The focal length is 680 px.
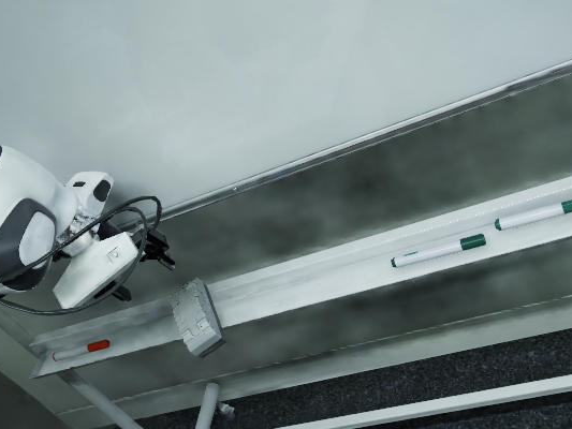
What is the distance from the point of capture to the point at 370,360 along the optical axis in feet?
5.837

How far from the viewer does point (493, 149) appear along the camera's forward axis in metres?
1.291

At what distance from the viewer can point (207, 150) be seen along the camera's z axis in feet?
3.221

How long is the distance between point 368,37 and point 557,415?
40.48 inches

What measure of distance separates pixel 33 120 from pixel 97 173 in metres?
0.133

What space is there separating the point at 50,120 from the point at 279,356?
1036mm

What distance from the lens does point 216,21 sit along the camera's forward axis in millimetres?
849

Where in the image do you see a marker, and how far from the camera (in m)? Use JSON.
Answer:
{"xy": [418, 259], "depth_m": 1.033}

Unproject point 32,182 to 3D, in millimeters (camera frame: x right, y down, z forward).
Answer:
(-313, -39, 840)

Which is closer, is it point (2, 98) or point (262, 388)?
point (2, 98)

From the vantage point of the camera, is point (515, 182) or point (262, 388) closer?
point (515, 182)

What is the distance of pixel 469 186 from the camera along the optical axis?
1357 mm

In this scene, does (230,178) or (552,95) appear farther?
(552,95)

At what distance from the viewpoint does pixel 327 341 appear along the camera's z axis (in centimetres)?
175.5

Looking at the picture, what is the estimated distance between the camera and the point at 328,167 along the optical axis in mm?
1367

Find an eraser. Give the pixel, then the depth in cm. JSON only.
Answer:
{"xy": [198, 321], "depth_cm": 111.9}

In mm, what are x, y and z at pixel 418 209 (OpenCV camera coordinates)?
(273, -10, 1415)

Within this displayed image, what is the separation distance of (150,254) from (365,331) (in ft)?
2.732

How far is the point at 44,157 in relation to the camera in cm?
103.4
